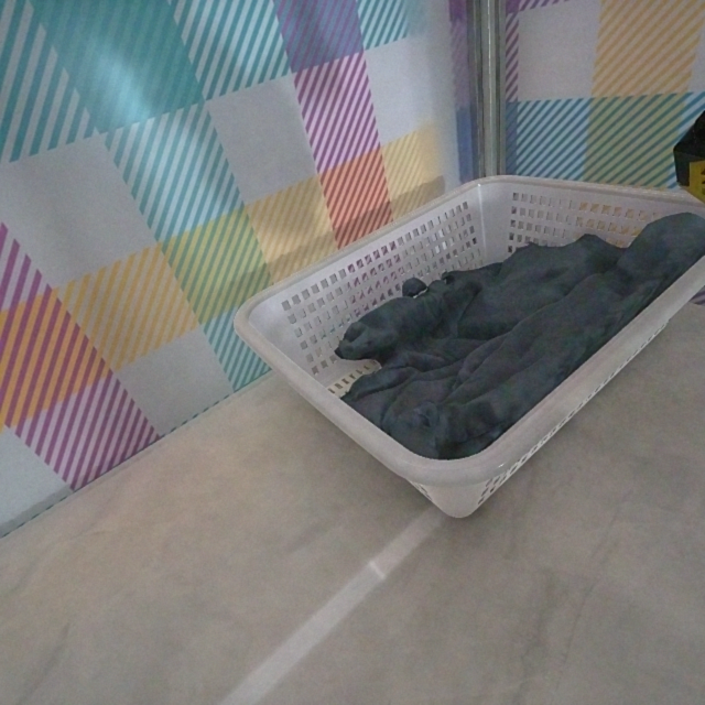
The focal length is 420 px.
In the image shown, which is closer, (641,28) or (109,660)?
(109,660)

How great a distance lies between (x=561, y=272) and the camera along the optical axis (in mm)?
390

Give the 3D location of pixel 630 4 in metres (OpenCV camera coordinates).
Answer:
(0.255, -0.319, 0.390)

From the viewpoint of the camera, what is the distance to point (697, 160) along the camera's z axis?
0.177m

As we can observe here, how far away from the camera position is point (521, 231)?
47.2cm

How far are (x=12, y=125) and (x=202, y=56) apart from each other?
0.146m

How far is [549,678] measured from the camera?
0.214m

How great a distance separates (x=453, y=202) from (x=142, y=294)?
331 mm

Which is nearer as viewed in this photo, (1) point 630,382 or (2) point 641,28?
(1) point 630,382

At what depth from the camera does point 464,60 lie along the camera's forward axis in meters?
0.497

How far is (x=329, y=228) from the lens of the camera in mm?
471

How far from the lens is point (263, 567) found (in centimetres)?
29.1

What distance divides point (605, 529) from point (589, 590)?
1.63 inches

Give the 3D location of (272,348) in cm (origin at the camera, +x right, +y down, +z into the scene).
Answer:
(-5.7, -0.3, 30.4)

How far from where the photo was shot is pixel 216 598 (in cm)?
28.2

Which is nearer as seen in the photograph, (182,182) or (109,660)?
(109,660)

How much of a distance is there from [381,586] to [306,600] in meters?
0.048
